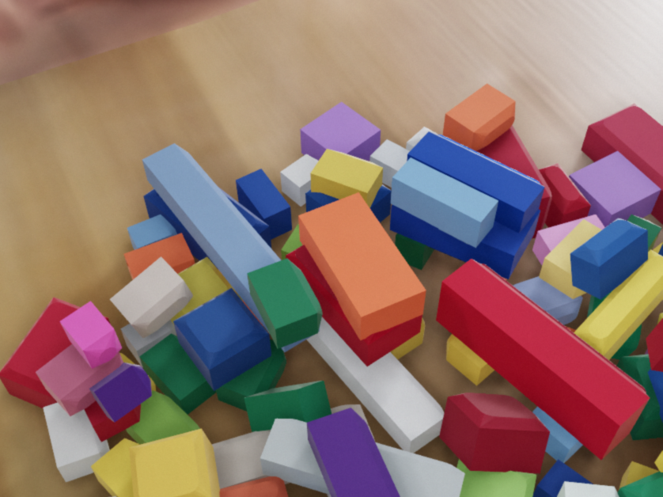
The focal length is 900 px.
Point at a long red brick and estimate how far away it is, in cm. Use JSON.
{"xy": [520, 329], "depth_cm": 19.4}
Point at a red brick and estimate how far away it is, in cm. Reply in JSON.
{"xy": [513, 434], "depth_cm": 18.6}
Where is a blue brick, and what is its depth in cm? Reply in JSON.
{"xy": [226, 343], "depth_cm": 20.2}
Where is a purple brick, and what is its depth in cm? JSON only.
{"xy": [340, 436], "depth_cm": 18.0}
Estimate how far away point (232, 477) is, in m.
0.195
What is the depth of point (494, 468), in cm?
18.7
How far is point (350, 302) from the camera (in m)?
0.198
